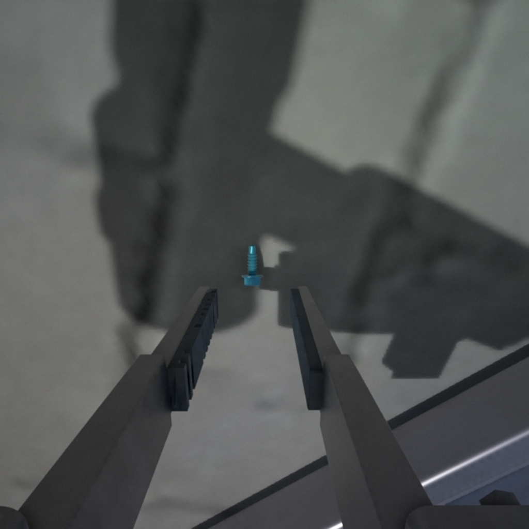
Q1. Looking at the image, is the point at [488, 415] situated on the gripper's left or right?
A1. Right.

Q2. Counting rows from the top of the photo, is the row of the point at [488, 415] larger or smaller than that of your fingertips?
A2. The row number is larger for the point at [488, 415].

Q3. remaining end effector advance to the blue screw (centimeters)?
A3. Estimated 2.9 cm.

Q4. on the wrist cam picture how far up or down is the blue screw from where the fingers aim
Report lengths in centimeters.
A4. Looks like 0.3 cm up.

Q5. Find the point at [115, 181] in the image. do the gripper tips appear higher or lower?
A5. In the image, the gripper tips appear lower than the point at [115, 181].

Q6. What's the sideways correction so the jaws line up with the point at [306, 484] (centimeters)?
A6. Looks like 2.9 cm to the right.

